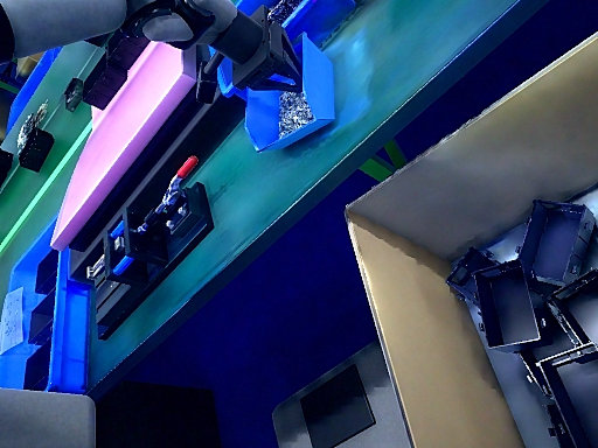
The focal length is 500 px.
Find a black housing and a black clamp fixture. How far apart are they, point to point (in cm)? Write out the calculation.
Black housing: pixel (517, 315), depth ≈ 78.7 cm
Black clamp fixture: pixel (120, 275), depth ≈ 84.4 cm
Offset across the image ≈ 64.5 cm
Depth offset = 84.4 − 78.7 = 5.7 cm
Distance = √(offset across the image² + depth offset²) = √(64.5² + 5.7²) = 64.8 cm
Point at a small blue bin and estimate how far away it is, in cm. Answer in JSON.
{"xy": [320, 96], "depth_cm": 67.4}
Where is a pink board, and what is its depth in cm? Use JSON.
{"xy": [172, 83], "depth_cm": 79.7}
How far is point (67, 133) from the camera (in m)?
1.567
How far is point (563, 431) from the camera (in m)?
0.653
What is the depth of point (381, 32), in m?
0.678
